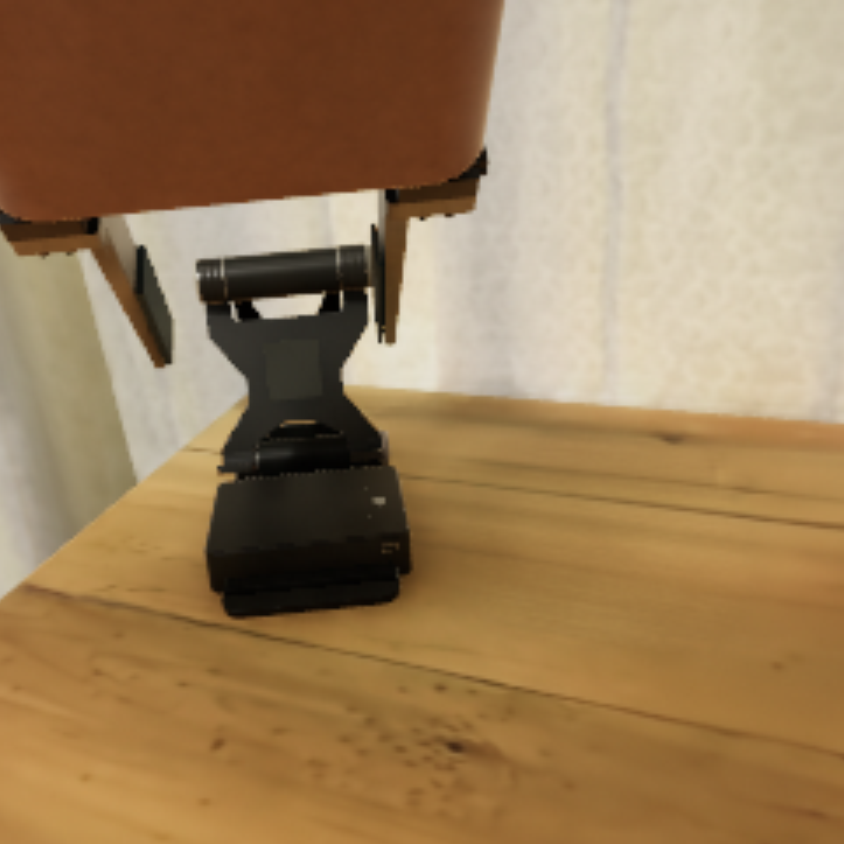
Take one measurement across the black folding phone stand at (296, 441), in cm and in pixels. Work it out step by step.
Actual size ≈ 16.9 cm
Edge pixels: (278, 252), (314, 612)
Size in the image = sqrt((314 - 278)^2 + (612 - 252)^2) = 362 px
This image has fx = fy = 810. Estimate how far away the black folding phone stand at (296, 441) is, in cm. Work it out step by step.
Depth = focal length * actual size / size in the image = 810 * 16.9 / 362 = 37.8 cm
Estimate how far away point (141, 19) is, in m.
0.178
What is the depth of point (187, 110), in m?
0.199
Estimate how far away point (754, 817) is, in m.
0.255
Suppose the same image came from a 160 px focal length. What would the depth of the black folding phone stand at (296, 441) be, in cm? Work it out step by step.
Depth = focal length * actual size / size in the image = 160 * 16.9 / 362 = 7.5 cm
